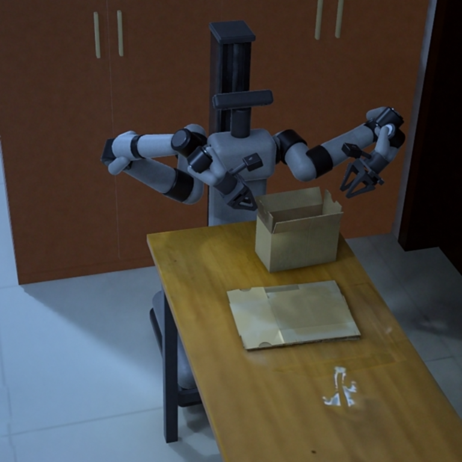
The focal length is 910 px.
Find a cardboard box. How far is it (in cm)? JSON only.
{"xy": [292, 237], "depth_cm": 244.4}
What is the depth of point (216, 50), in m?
2.69
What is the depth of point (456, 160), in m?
3.69
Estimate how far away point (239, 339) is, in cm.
226.0
